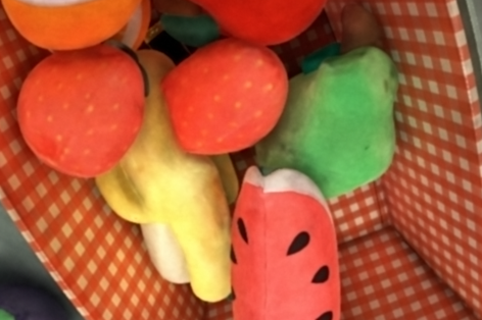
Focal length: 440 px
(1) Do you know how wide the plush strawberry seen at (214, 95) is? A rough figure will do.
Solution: Just about 5 centimetres.
